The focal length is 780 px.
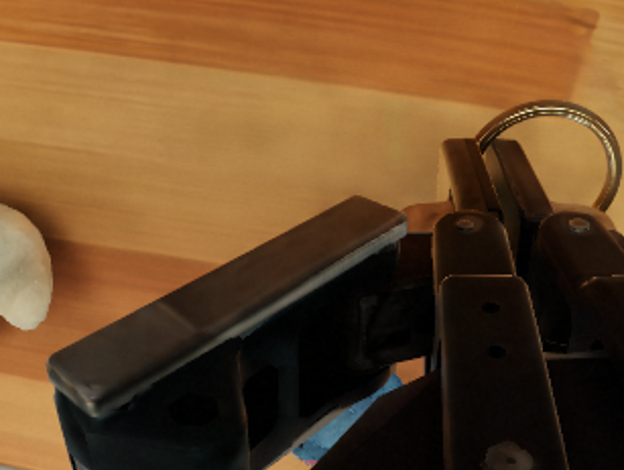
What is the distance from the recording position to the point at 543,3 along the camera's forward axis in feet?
0.606

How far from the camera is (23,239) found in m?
0.204

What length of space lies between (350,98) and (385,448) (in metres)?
0.129

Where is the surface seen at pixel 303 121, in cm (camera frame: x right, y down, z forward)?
(-0.2, -3.0, 20.4)

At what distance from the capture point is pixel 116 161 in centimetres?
21.2

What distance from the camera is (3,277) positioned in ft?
0.657

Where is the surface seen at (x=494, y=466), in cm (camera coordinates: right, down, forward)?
(1.8, 2.3, 7.2)

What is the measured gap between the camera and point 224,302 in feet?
0.324

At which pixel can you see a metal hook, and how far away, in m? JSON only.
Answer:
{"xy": [612, 184], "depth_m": 0.165}

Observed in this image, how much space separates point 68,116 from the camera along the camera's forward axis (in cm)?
20.5

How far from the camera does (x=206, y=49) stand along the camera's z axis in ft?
0.638

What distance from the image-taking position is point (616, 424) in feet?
0.282

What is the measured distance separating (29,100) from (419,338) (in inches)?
5.28
